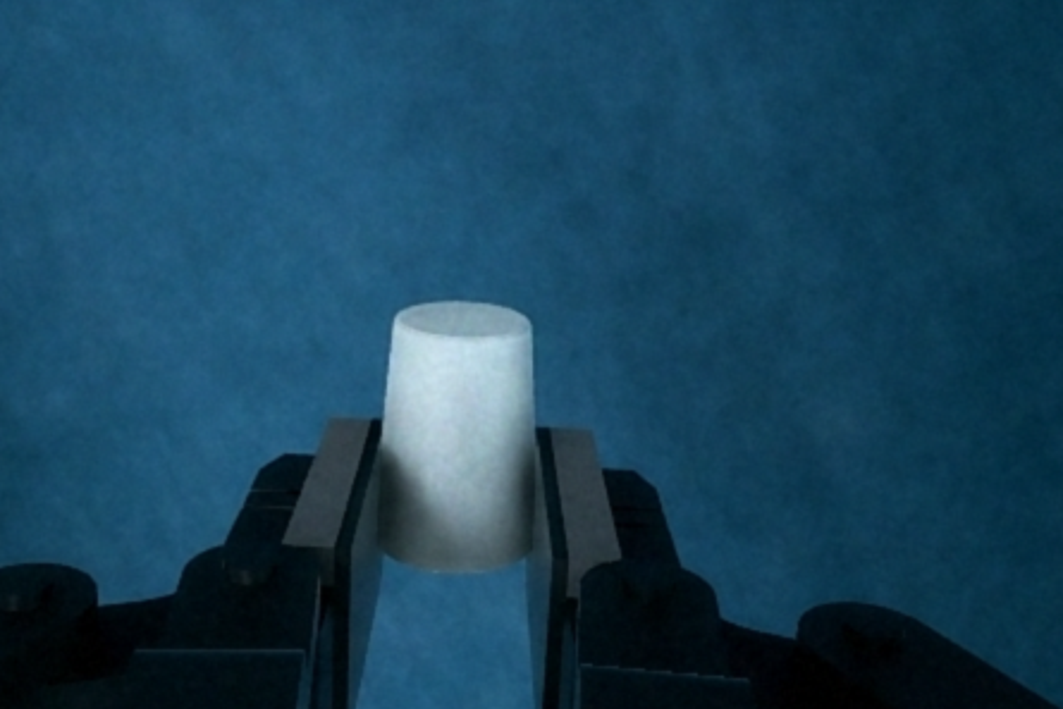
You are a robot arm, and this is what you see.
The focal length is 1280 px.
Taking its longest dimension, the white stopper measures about 1.2 inches.
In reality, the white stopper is 0.7 inches wide.
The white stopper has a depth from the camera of 5.5 inches.
